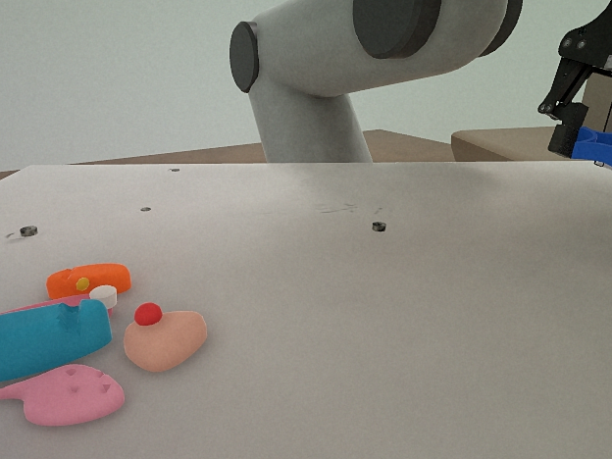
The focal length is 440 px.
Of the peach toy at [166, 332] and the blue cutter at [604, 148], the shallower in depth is the peach toy.
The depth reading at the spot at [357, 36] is 484mm.
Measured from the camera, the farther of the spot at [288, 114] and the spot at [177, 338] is the spot at [288, 114].
